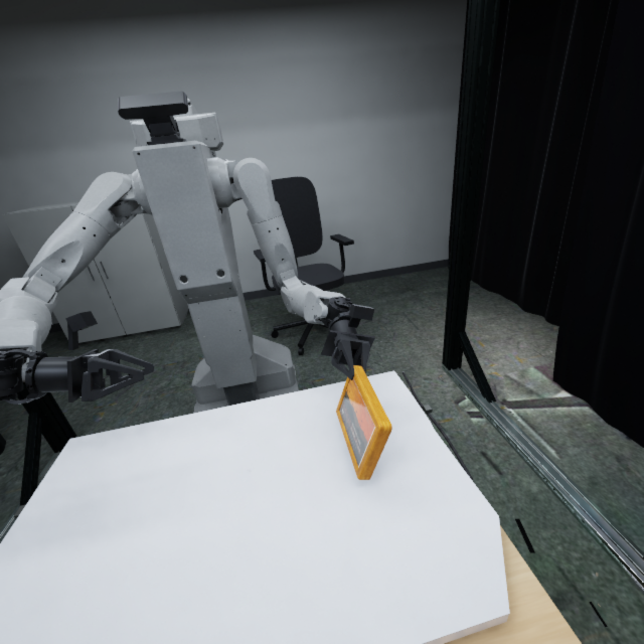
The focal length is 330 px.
Work out how far the point at <122, 207> is from the camera's viewpoint.
a: 4.62m
b: 2.19m
c: 1.04m
d: 0.49m
-> c
Compute the depth of the point at <296, 243> in camera coordinates.
a: 1.56m
b: 3.91m
c: 2.47m
-> c
Please tell me the depth of the point at <313, 276> as seen from the camera.
a: 3.92m
b: 2.33m
c: 6.60m
d: 1.39m
-> b
Which is the closer of the two, the point at <456, 390> or the point at <349, 328>?
a: the point at <456, 390>
b: the point at <349, 328>
-> b
